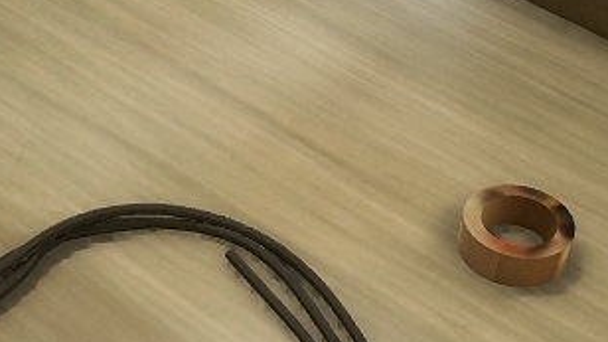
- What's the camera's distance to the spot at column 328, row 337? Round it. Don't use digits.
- Fifty-five centimetres.
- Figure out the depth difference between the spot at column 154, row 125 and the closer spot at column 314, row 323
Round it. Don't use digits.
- Twelve centimetres.
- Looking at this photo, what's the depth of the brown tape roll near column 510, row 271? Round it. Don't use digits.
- Fifty-eight centimetres.
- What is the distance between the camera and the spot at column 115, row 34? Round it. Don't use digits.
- Seventy-five centimetres.
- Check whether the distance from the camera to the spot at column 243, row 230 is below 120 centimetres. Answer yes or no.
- Yes.
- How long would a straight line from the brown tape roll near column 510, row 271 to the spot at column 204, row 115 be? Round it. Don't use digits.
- Twenty-one centimetres.
